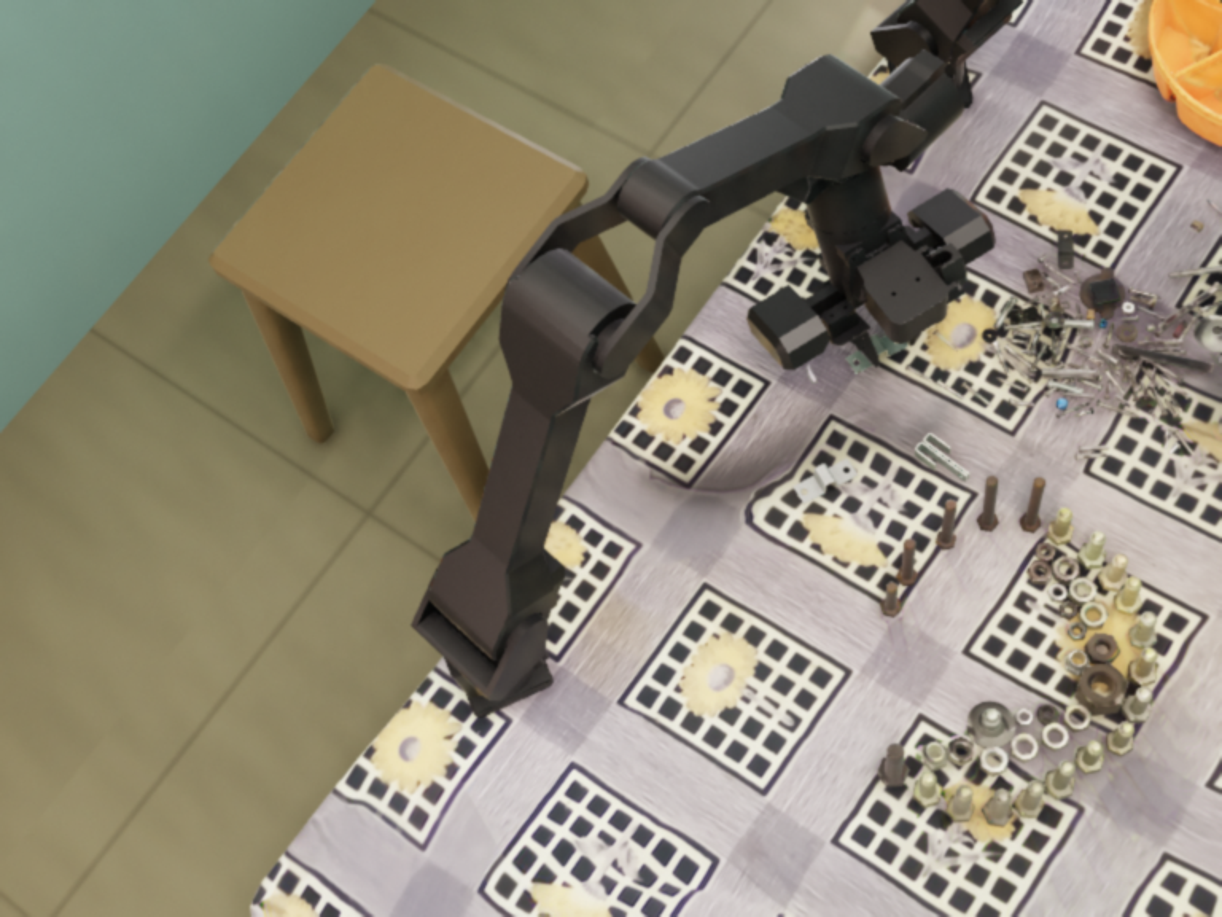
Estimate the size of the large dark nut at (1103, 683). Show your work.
Physical size ≈ 3.9 cm
Edges: (1092, 716), (1110, 664)
Apparent size = √((1110 − 1092)² + (716 − 664)²) = 55 px
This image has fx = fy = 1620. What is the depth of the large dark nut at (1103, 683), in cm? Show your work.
Distance = focal length × physical size / apparent size = 1620 × 3.9 / 55 = 114.9 cm
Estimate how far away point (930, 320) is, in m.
1.148
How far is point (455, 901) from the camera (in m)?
1.167
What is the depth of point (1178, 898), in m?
1.104
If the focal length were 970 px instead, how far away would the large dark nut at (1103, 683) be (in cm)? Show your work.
Distance = focal length × physical size / apparent size = 970 × 3.9 / 55 = 68.8 cm
